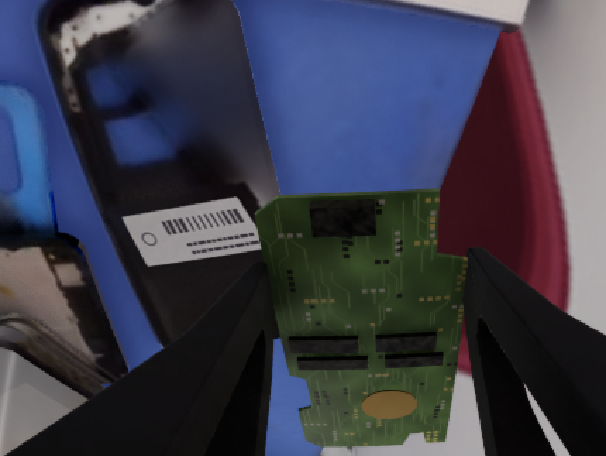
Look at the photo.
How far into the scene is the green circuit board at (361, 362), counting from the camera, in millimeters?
128
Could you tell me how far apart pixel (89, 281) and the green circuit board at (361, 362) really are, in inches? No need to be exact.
4
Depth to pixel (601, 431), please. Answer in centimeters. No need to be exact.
5
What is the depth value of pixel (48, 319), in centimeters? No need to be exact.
18
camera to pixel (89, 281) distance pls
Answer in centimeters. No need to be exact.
17
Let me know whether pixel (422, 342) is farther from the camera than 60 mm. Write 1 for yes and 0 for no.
1
